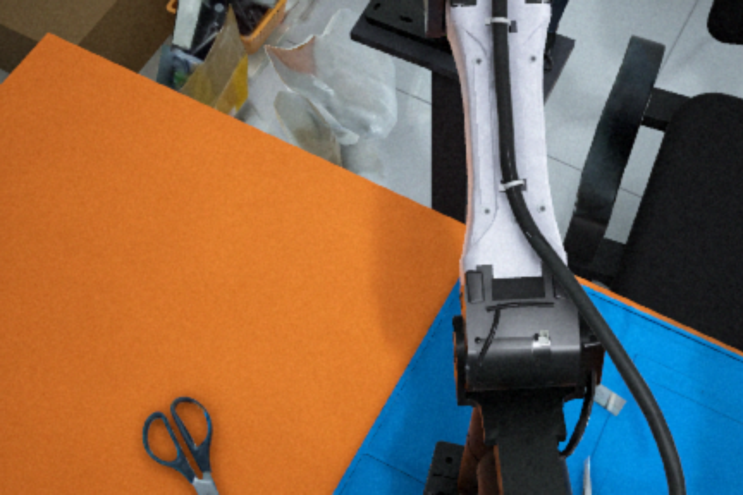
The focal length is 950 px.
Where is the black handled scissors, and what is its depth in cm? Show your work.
Position in the image: (202, 458)
Edge pixels: (144, 450), (211, 444)
Span in pixels = sqrt((211 - 144)^2 + (450 - 444)^2) = 67 px
Physical span ≈ 5.7 cm
Depth = focal length * physical span / span in pixels = 950 * 5.7 / 67 = 80.8 cm
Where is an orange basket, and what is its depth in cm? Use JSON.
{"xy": [253, 43], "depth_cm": 182.1}
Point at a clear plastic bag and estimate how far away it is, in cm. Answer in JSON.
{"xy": [343, 78], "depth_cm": 161.8}
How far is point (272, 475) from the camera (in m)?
0.816
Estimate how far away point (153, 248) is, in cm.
91.5
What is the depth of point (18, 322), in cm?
87.9
